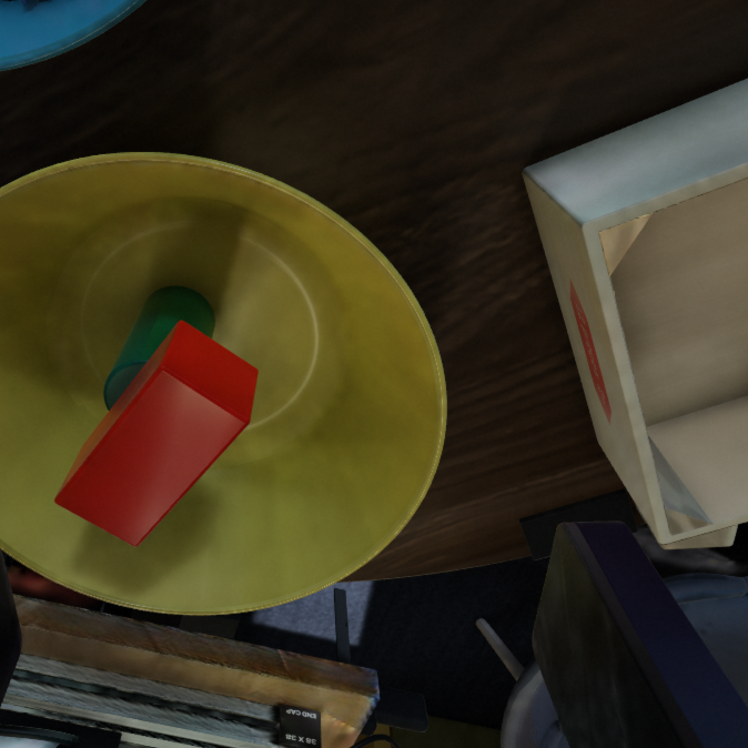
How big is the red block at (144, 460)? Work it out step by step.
True span ≈ 6.6 cm
Endpoints: (95, 525), (230, 350)
Apparent span = √((230 − 95)² + (525 − 350)²) = 221 px
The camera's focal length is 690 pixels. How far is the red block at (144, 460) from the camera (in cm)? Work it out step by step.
Distance = focal length × true span ÷ apparent span = 690 × 6.6 ÷ 221 = 20.6 cm
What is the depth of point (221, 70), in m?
0.232
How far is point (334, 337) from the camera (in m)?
0.272
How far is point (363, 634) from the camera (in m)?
1.912
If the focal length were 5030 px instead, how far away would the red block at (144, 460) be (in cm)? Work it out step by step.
Distance = focal length × true span ÷ apparent span = 5030 × 6.6 ÷ 221 = 150.2 cm
